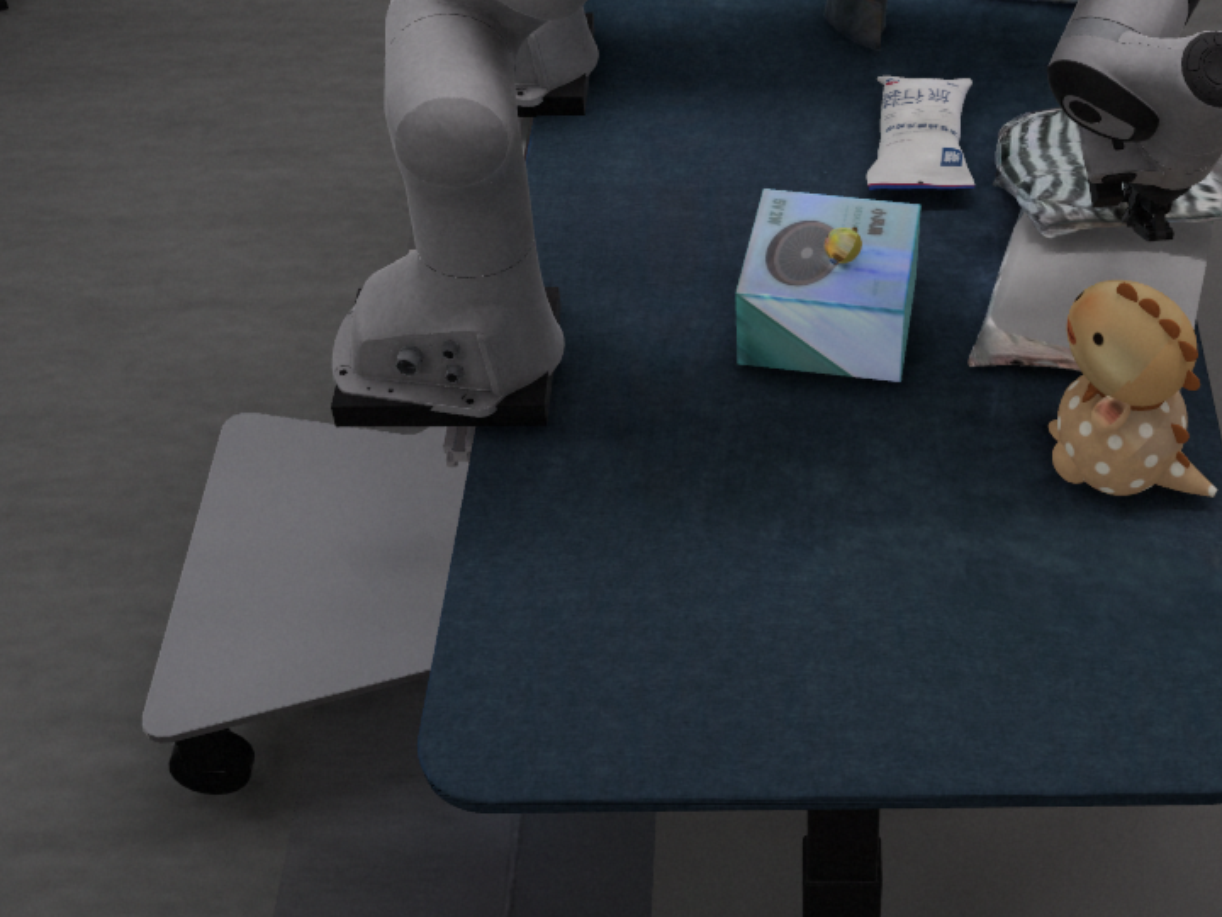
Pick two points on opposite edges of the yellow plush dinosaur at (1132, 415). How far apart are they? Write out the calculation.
Physical size ≈ 20.0 cm
Endpoints: (1132, 282), (1132, 493)
Size in pixels = 493 − 282 = 211 px
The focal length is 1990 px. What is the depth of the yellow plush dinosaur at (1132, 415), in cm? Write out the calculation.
Depth = focal length × physical size / size in pixels = 1990 × 20.0 / 211 = 188.6 cm
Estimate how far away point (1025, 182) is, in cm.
207.3
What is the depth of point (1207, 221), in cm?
203.5
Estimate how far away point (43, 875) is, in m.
2.410
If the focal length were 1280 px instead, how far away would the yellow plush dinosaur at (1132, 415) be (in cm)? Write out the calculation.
Depth = focal length × physical size / size in pixels = 1280 × 20.0 / 211 = 121.3 cm
